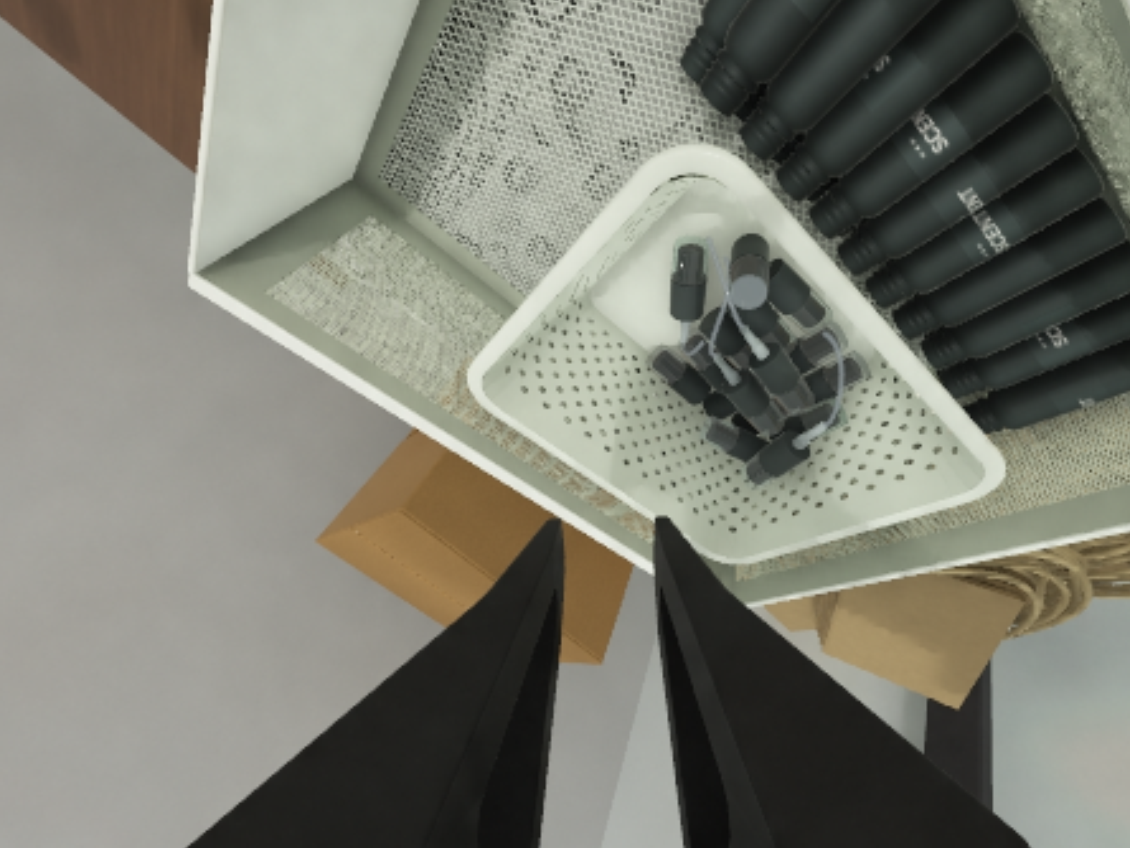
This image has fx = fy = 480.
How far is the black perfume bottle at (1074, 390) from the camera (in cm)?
22.0
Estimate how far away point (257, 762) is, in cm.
58.2
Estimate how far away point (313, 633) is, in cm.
66.5
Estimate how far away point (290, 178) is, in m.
0.218
